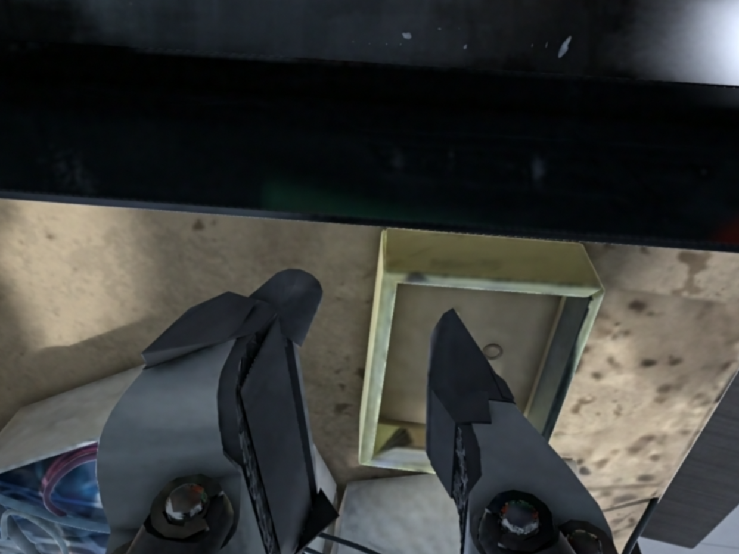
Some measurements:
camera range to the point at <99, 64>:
21.5 centimeters
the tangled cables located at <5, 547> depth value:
31.0 centimeters
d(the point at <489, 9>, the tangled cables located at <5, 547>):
33.9 centimeters
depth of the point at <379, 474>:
33.6 centimeters
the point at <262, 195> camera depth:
15.3 centimeters
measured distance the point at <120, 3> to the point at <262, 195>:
10.5 centimeters
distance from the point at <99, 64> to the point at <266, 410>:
17.3 centimeters
